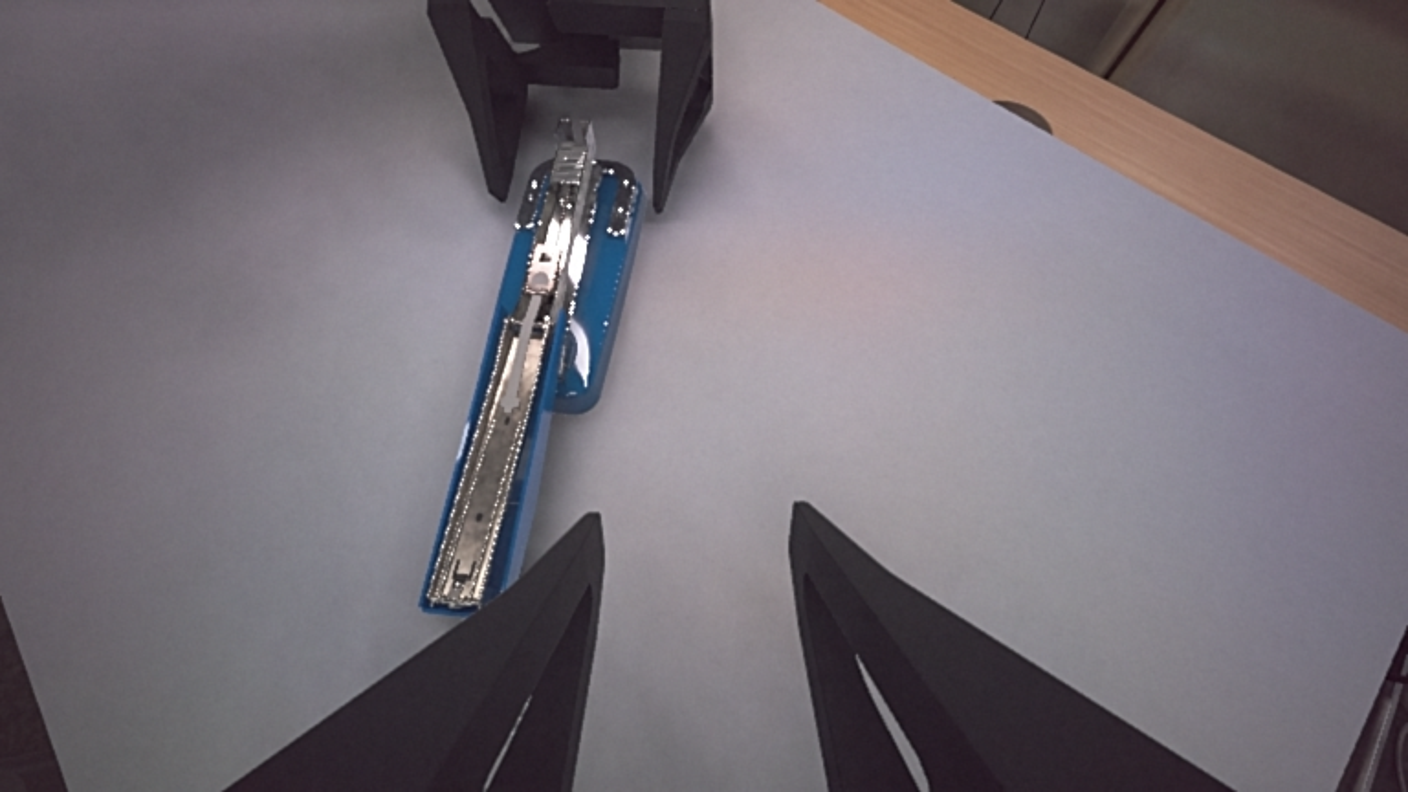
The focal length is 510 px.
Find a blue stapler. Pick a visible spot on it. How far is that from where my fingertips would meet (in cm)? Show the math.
Where the fingertips would meet: pixel (696, 530), depth ≈ 11.2 cm
Blue stapler: pixel (525, 363), depth ≈ 19.8 cm
Ahead = object depth - fingertip depth = 19.8 - 11.2 = 8.6 cm
Right of the fingertips ≈ -6.8 cm
Down from the fingertips ≈ -4.2 cm
Total distance = sqrt(ahead^2 + right^2 + down^2) = sqrt(8.6^2 + (-6.8)^2 + (-4.2)^2) = 11.7 cm
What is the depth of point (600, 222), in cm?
24.4
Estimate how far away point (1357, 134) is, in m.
0.935
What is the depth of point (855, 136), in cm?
28.7
